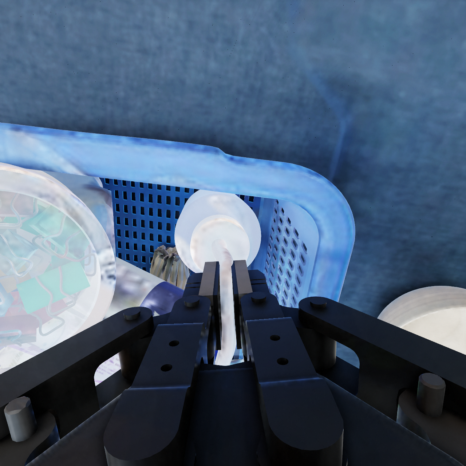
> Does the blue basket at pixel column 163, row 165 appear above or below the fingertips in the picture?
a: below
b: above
b
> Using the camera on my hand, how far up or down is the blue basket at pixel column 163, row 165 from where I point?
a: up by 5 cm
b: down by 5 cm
a
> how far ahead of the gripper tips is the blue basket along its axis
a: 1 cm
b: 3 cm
b
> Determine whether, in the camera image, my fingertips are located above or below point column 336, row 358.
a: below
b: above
b
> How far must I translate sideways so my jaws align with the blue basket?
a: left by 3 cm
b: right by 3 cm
a
